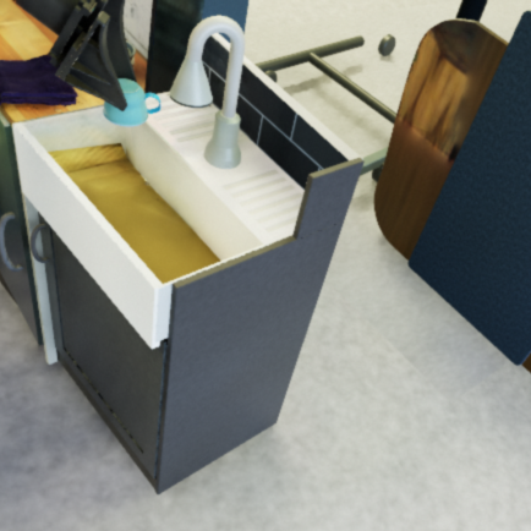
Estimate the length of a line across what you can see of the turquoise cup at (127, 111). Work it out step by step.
Actual size ≈ 5.4 cm
Opposite edges: (119, 125), (141, 89)
Size in the image = √((141 − 119)² + (125 − 89)²) = 42 px
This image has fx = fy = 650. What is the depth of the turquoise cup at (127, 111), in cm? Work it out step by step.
Distance from the camera = focal length × actual size ÷ size in the image = 650 × 5.4 ÷ 42 = 83.6 cm
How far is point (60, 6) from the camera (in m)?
0.73
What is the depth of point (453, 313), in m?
1.63
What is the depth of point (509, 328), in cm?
153.4
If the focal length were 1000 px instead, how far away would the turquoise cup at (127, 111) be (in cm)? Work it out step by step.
Distance from the camera = focal length × actual size ÷ size in the image = 1000 × 5.4 ÷ 42 = 128.6 cm
